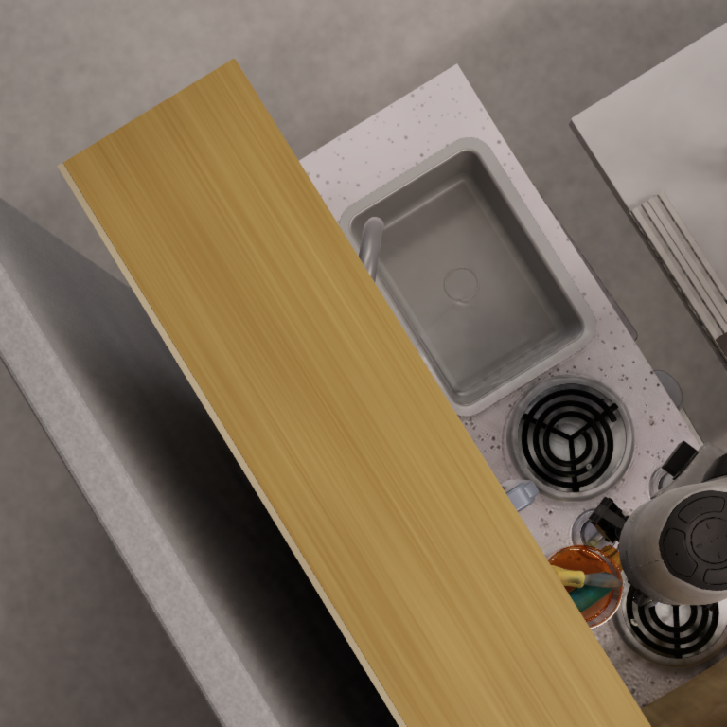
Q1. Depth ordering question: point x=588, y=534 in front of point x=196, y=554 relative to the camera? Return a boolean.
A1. false

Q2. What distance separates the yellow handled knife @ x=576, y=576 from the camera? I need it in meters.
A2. Depth: 1.50 m.

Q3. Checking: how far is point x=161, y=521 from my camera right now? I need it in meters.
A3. Somewhere near 1.16 m.

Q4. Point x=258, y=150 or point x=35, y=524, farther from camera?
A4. Farther: point x=35, y=524

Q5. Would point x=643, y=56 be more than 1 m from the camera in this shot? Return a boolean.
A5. true

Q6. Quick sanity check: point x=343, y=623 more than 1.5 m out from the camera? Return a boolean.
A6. false

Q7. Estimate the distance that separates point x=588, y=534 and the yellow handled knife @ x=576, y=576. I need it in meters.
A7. About 0.05 m, straight-line.

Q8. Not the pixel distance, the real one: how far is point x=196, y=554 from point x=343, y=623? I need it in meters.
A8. Best guess: 0.18 m.

